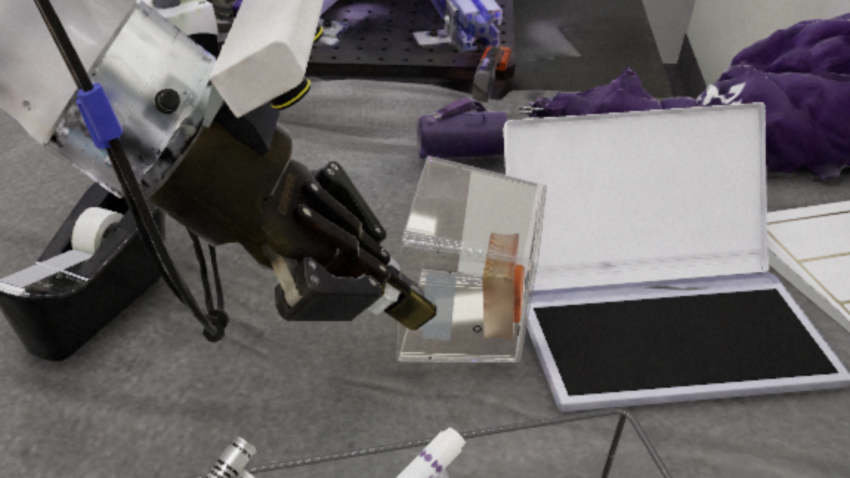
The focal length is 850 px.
Along the viewing direction, how far away is the clear box near (466, 227)? Answer: 49.4 cm
gripper aperture needed for the clear box near (466, 227)? Answer: 7.7 cm
Report the longest visible dimension of the clear box near (466, 227). Answer: 12.2 cm
